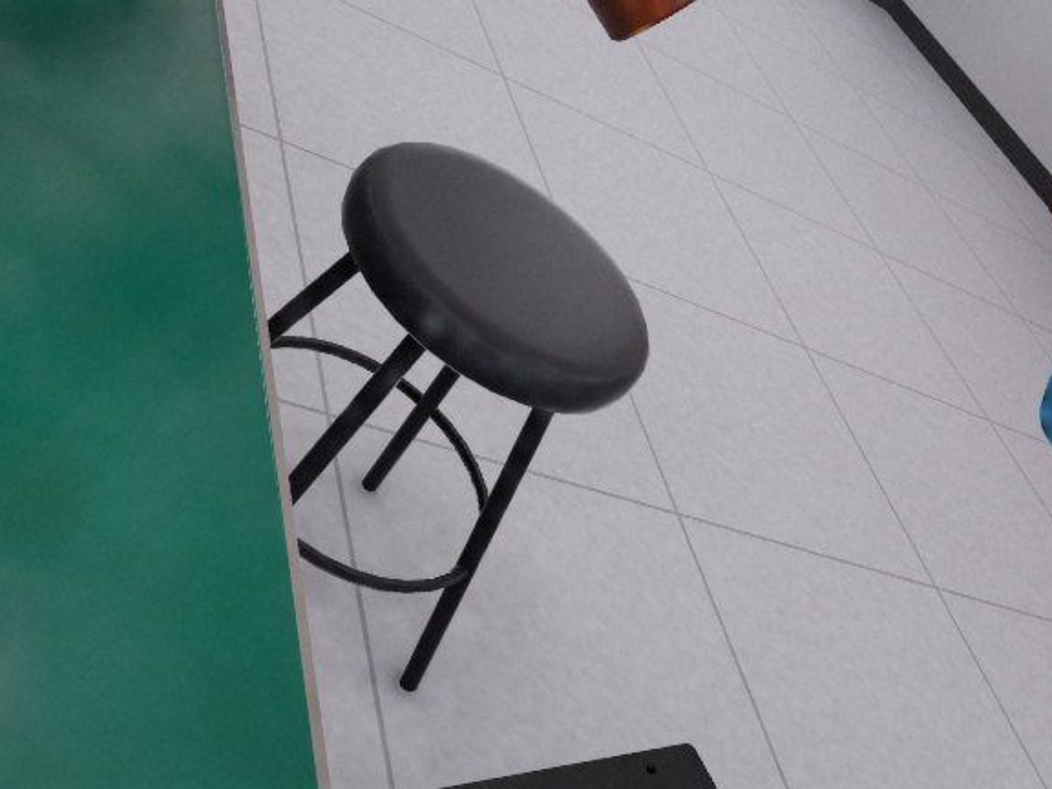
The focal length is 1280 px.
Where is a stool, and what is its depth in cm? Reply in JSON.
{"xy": [466, 236], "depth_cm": 112.4}
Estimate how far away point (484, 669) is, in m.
1.468
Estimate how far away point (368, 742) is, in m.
1.304
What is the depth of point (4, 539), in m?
0.275
